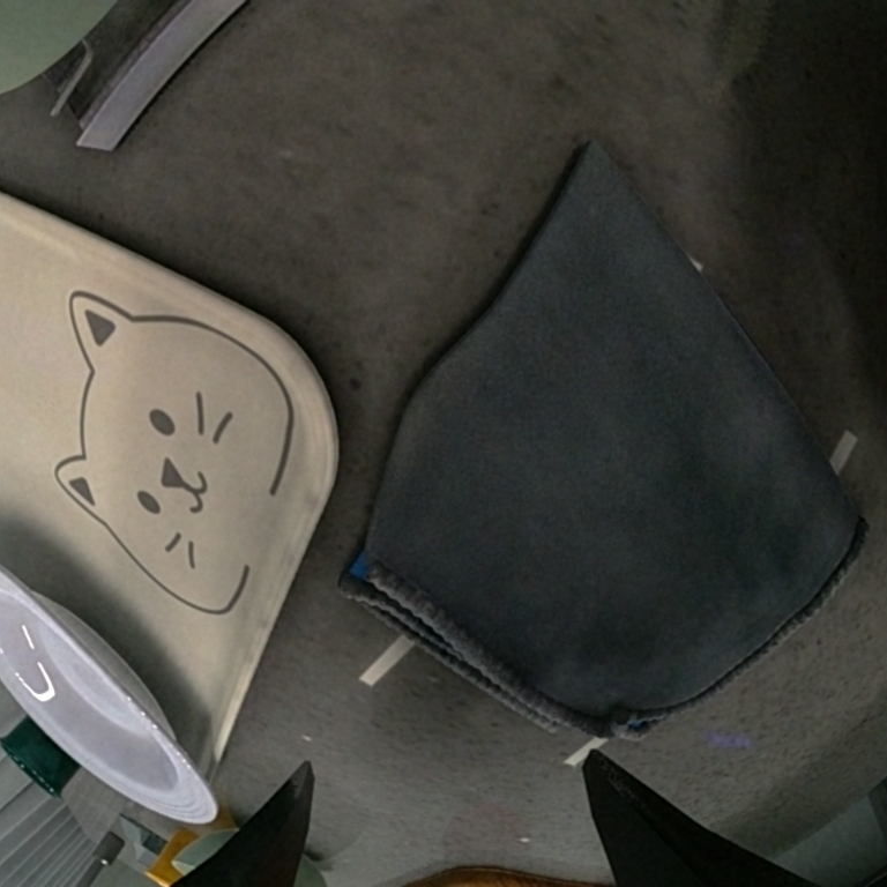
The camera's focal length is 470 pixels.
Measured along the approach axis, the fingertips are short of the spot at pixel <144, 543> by 3.0 inches.
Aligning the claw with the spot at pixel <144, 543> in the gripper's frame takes 4.6 inches to the left and 0.7 inches up.
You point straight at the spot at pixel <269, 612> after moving 2.2 inches to the left and 0.5 inches up.
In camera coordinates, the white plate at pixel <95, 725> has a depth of 9.7 inches.
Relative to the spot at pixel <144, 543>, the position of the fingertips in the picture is lower.
